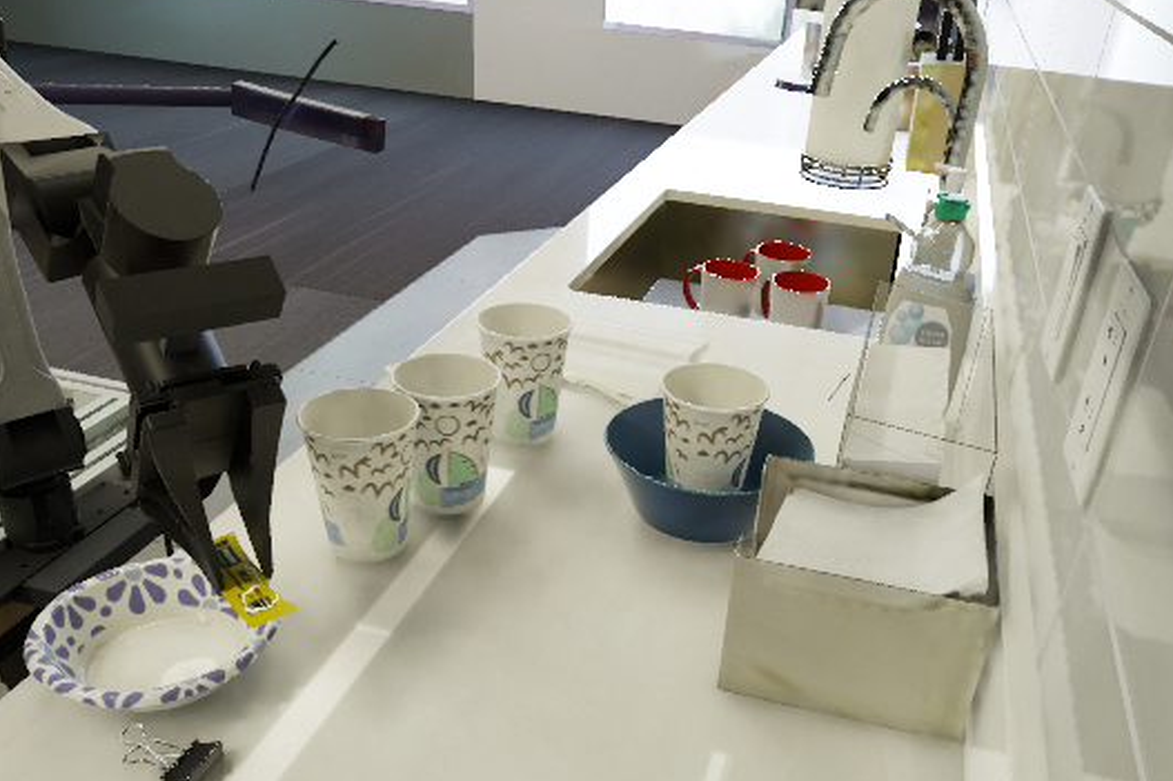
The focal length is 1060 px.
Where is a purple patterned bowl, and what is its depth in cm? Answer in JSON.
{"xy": [134, 635], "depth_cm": 71.8}
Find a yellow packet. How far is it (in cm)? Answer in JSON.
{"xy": [270, 604], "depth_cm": 62.7}
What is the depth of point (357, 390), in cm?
81.2
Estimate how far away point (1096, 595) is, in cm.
49.5
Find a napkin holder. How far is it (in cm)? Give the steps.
Position in the image: (838, 637)
Edge pixels: (732, 566), (994, 624)
Apparent size = √((994 - 732)² + (624 - 566)²) = 268 px
True size ≈ 16.0 cm
Distance = focal length · true size / apparent size = 1060 · 16.0 / 268 = 63.3 cm
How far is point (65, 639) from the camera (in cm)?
68.0
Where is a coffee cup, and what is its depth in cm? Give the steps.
Position in the image: (366, 441)
Edge pixels: (358, 387), (358, 562)
Apparent size = 562 - 387 = 175 px
True size ≈ 13.4 cm
Distance = focal length · true size / apparent size = 1060 · 13.4 / 175 = 81.2 cm
